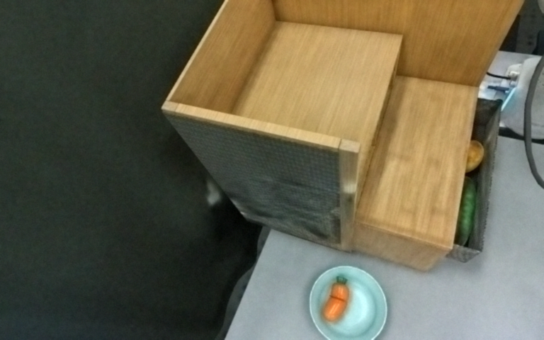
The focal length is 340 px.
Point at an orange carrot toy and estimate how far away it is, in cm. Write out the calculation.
Position in the image: (337, 292)
Opposite edges: (330, 321), (345, 278)
Apparent size = sqrt((345 - 330)^2 + (321 - 278)^2) = 46 px
Actual size: about 7.7 cm
Depth = focal length * actual size / apparent size = 340 * 7.7 / 46 = 56.9 cm
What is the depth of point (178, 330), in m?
0.81
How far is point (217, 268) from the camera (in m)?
0.94
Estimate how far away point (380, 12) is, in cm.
51.6
